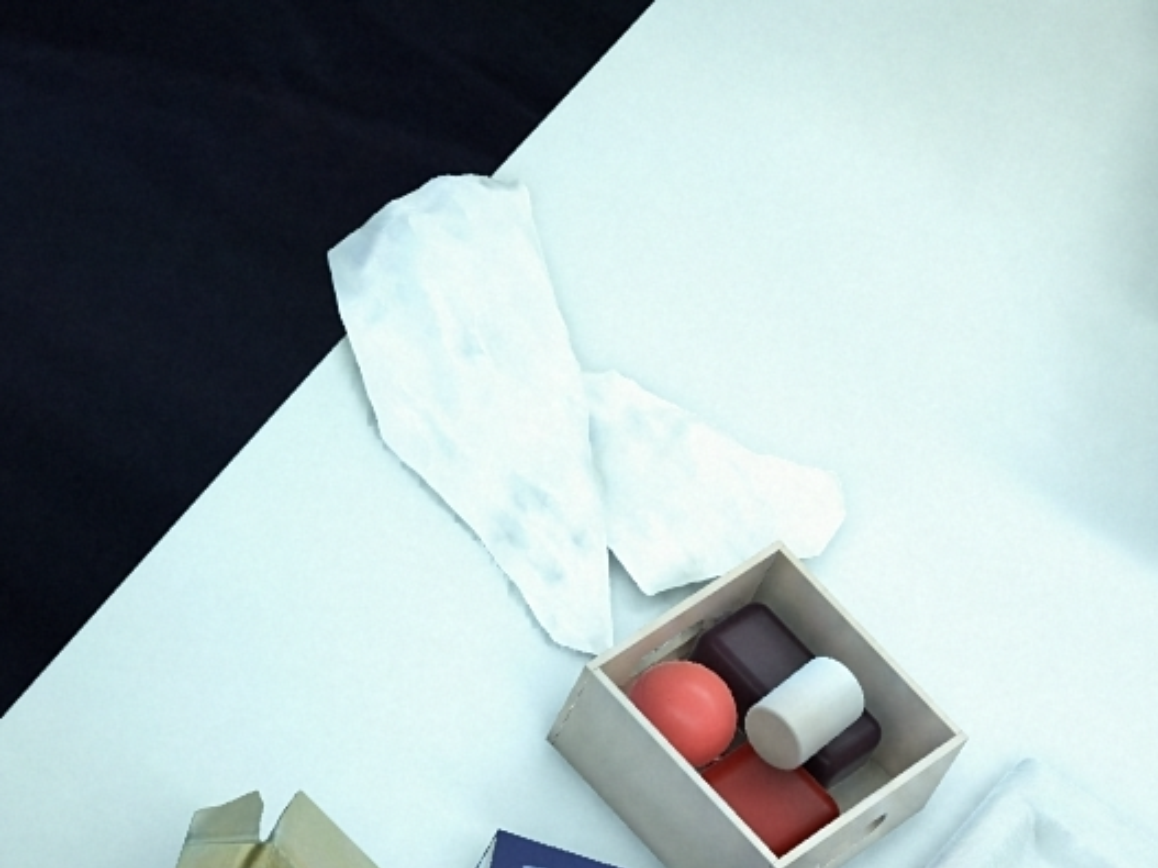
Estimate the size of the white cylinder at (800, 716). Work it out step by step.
Real span: about 5.6 cm
Edges: (755, 752), (852, 675)
Span in pixels = sqrt((852 - 755)^2 + (752 - 675)^2) = 124 px
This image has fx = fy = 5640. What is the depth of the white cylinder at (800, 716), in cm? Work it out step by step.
Depth = focal length * real span / span in pixels = 5640 * 5.6 / 124 = 254.7 cm
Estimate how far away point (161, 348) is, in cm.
359.5
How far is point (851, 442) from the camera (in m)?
2.731
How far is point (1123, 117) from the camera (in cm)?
291.1
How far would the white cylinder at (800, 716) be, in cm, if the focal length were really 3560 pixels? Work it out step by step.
Depth = focal length * real span / span in pixels = 3560 * 5.6 / 124 = 160.8 cm
